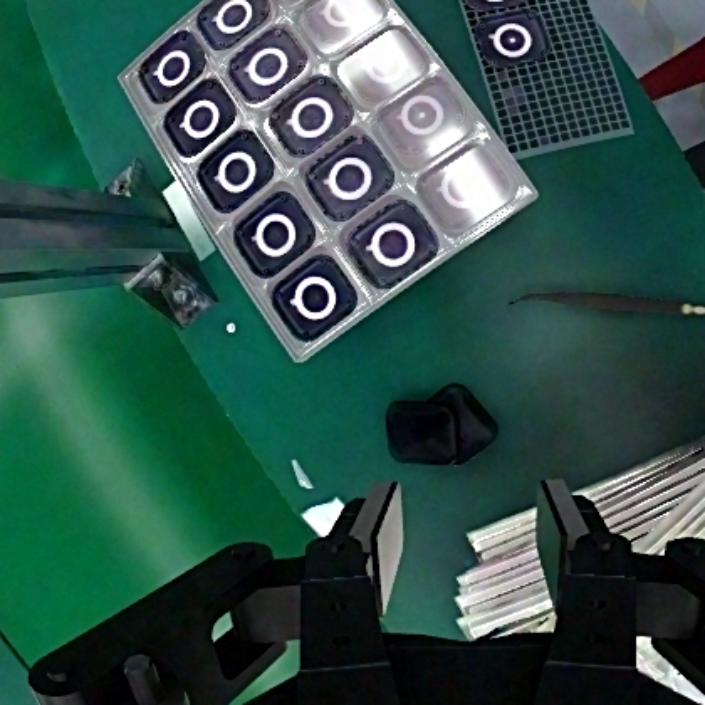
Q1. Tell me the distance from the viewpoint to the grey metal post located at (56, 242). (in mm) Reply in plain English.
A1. The grey metal post located at (56, 242) sits about 228 mm away.

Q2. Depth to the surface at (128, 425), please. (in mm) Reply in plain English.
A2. The camera is 401 mm from the surface at (128, 425).

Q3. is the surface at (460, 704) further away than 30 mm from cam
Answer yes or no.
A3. yes

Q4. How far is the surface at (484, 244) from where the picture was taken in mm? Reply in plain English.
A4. 319 mm.

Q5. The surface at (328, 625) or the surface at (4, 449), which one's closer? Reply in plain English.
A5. It's the surface at (328, 625).

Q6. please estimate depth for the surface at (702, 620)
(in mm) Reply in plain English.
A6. It's 86 mm away.

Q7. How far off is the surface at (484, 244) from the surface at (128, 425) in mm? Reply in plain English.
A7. Best guess: 292 mm.

